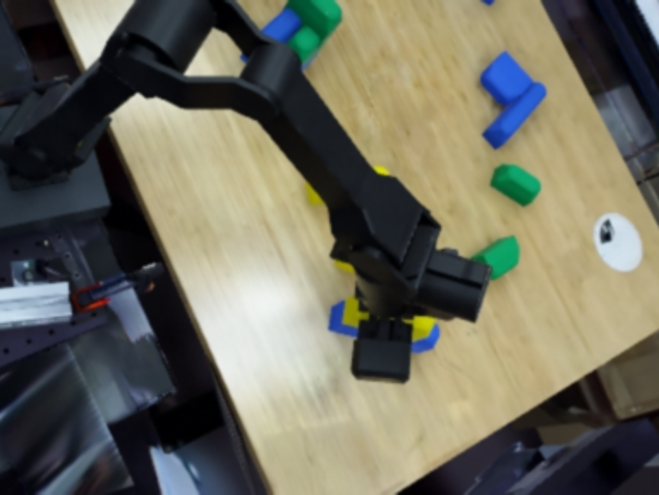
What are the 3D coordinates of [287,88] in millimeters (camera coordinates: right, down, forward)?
(-30, -114, 538)

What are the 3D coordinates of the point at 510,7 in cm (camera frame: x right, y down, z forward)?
(29.3, -38.8, 121.9)

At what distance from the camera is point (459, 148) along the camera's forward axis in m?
1.094

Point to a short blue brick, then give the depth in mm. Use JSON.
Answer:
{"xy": [501, 88], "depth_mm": 1122}

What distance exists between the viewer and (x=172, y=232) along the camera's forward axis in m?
0.885

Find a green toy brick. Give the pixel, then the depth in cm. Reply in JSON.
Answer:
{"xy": [522, 181], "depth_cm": 107.2}

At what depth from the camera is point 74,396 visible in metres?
0.828

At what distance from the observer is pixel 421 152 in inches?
41.93

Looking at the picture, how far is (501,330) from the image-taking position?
1033mm

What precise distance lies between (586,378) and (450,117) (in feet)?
2.562

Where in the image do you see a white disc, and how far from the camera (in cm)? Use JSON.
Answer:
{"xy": [618, 256], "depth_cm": 115.5}

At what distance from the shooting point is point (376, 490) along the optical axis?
89.6cm

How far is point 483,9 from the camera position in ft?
3.915

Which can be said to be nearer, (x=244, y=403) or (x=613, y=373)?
(x=244, y=403)

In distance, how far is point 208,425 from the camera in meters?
1.559

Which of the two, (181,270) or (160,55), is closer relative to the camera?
(160,55)

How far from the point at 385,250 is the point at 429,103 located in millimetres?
514

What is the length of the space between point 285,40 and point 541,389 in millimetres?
577

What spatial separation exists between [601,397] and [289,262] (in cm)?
95.6
